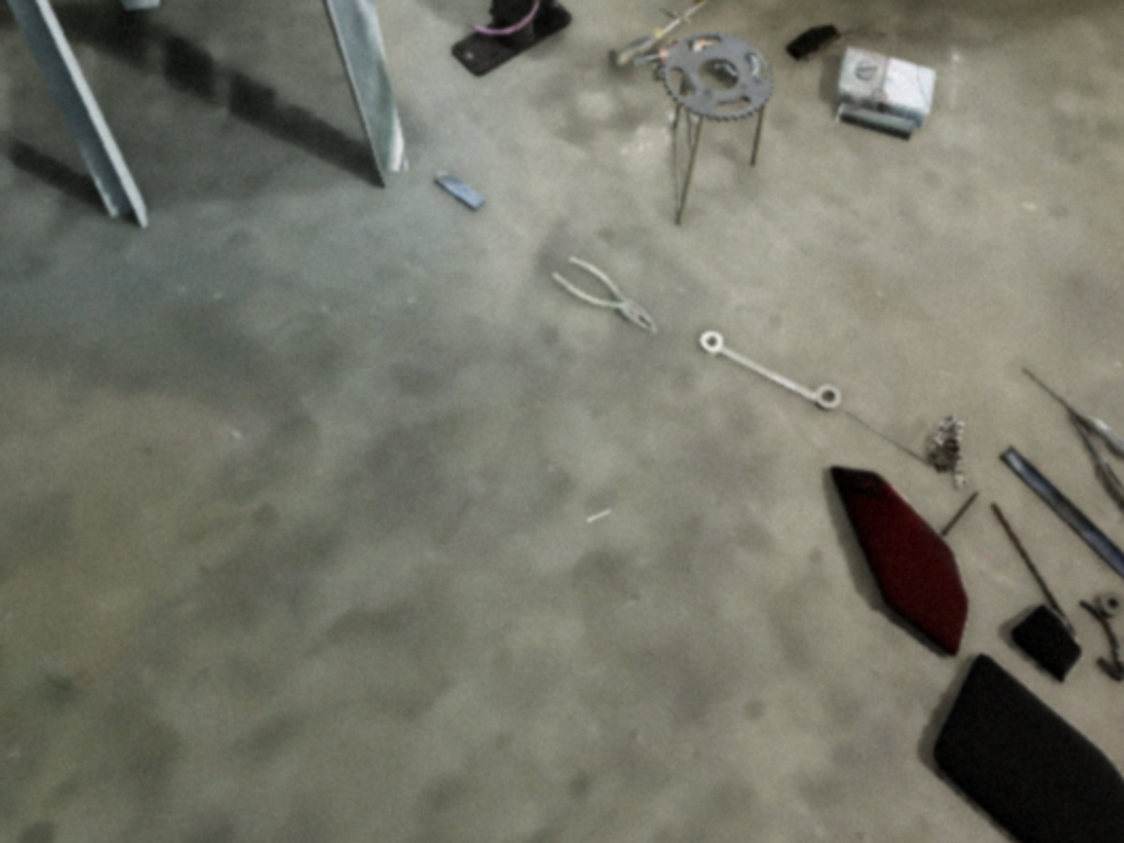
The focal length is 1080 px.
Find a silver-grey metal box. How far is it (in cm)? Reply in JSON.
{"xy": [879, 91], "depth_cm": 173.9}
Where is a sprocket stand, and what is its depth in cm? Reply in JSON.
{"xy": [675, 60], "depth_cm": 150.1}
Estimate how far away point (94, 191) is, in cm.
153.6
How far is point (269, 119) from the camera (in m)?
1.622
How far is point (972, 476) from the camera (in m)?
1.524
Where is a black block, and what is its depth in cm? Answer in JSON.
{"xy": [1038, 637], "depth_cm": 140.4}
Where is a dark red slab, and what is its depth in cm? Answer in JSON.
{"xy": [922, 603], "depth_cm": 139.3}
